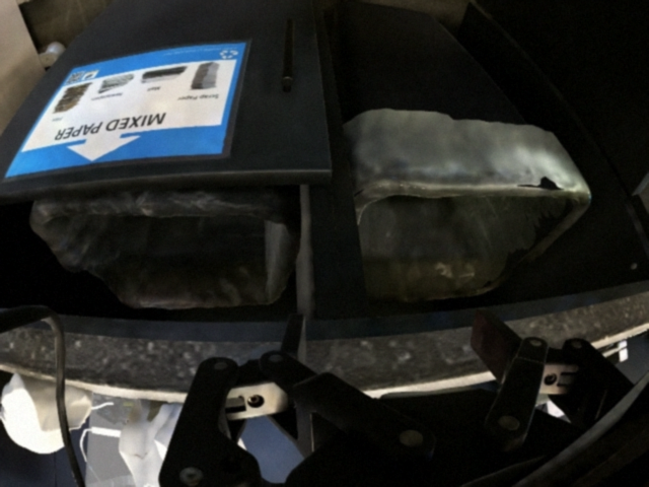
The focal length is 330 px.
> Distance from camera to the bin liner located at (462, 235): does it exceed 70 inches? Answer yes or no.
no
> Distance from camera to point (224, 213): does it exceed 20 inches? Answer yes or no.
no
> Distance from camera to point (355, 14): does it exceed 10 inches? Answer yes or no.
yes
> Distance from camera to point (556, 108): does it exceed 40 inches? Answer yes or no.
no
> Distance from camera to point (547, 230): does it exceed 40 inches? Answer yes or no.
no
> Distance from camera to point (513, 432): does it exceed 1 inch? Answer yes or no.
yes
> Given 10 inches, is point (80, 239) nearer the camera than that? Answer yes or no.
no
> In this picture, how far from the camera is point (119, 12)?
roughly 18.1 inches
